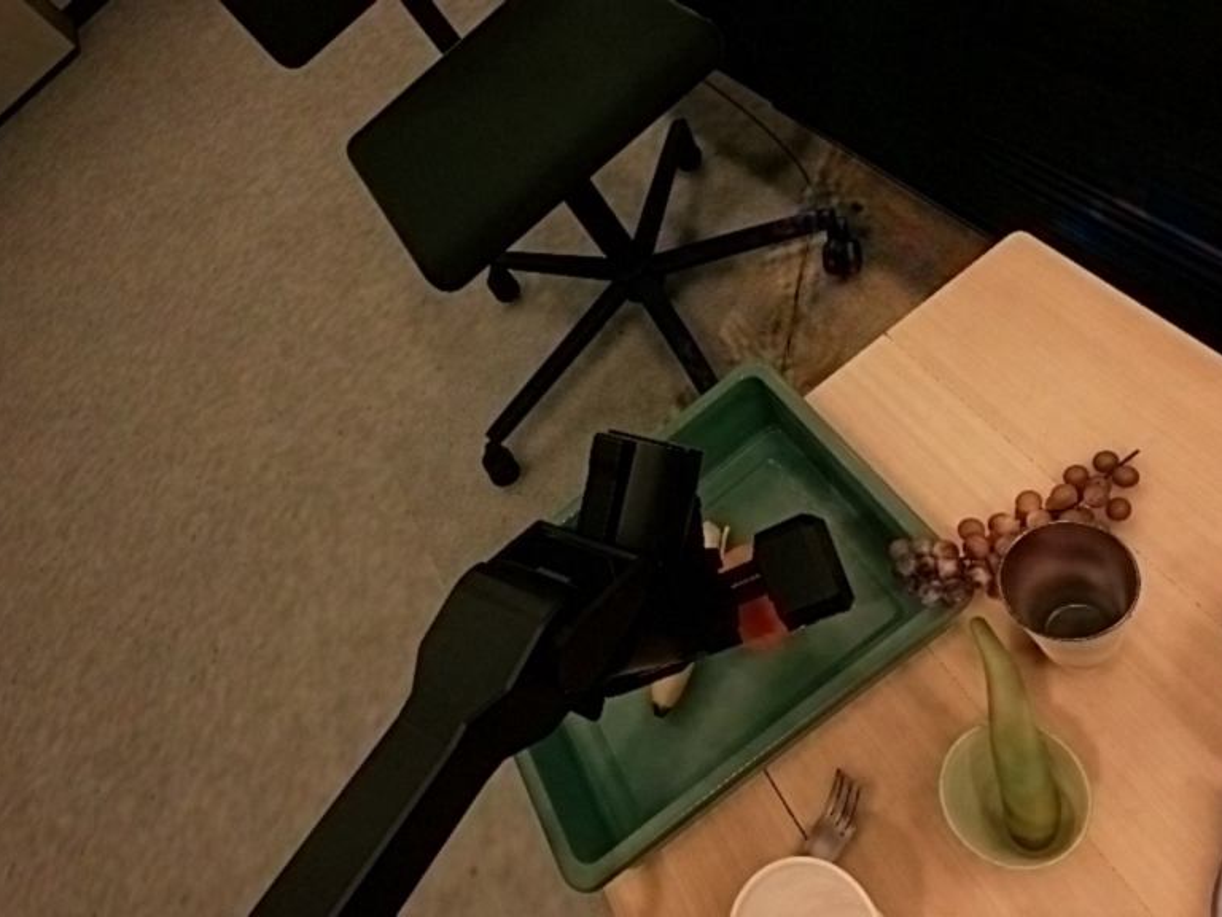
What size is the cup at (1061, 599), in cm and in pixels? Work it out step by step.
Actual size ≈ 7.6 cm
Edge pixels: (1027, 631), (1124, 543)
Size in pixels = √((1124 - 1027)² + (631 - 543)²) = 131 px
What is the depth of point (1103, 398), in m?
0.660
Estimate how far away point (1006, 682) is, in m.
0.477
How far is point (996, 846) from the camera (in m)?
0.534
